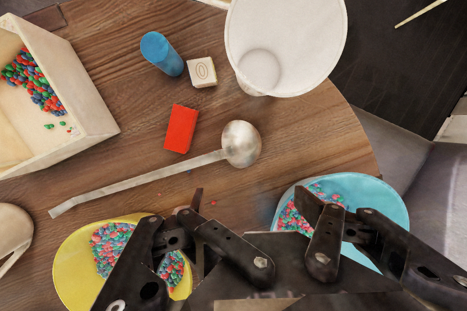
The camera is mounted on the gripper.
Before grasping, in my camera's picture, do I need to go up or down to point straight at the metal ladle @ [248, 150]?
up
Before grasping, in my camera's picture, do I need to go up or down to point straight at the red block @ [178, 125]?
up
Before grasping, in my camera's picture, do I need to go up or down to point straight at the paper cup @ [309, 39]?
up
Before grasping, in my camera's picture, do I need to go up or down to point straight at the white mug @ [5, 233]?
down
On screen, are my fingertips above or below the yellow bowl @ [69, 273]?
above
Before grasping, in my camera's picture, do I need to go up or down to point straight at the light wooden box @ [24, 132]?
up
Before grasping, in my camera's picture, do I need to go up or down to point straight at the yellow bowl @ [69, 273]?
down
